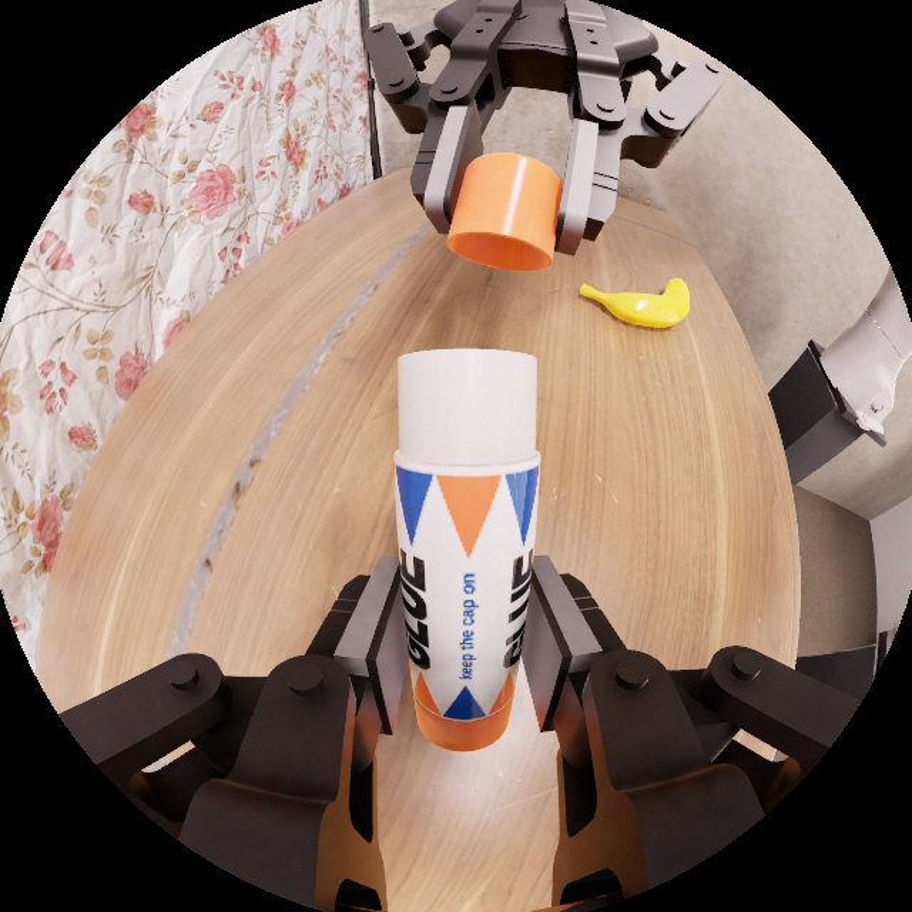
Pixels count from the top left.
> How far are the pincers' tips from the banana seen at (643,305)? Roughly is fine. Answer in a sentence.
Measured from the fingertips, the banana seen at (643,305) is 32 cm away.
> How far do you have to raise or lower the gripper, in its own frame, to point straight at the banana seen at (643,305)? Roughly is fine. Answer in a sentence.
For the arm to point straight at the banana seen at (643,305), its up/down shift in the tool frame is 15 cm up.
